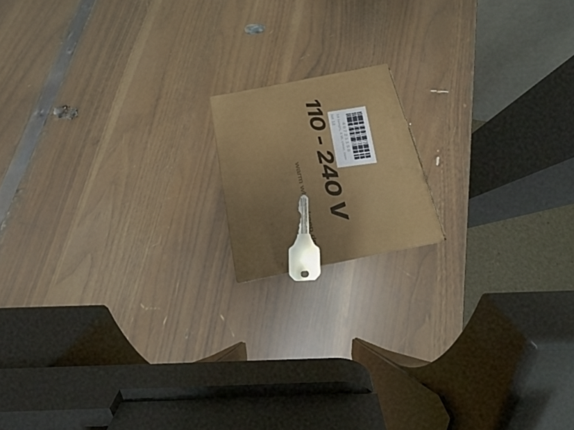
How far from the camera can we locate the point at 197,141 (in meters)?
0.323

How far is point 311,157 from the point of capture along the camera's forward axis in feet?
0.731

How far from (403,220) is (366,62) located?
0.219 metres

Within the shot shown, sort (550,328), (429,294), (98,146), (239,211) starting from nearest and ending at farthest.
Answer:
(550,328), (239,211), (429,294), (98,146)

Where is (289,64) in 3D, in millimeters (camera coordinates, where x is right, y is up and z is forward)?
(5, 180, 335)

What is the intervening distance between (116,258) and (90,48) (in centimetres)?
25.1

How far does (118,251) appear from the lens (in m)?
0.307

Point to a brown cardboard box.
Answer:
[350,131]

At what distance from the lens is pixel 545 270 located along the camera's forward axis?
3.641 ft

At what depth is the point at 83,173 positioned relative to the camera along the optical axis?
322mm

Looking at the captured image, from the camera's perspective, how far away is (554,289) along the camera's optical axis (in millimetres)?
1098

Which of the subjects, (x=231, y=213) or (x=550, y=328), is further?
(x=231, y=213)

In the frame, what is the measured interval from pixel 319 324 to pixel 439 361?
233 millimetres

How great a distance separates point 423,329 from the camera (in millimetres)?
282

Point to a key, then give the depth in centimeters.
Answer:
(297, 255), 21.1 centimeters

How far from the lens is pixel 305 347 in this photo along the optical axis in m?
0.284

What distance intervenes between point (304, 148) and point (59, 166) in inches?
10.72

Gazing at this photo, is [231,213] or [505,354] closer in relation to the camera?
[505,354]

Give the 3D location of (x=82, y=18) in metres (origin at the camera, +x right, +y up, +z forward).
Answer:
(-0.247, 0.243, 0.355)
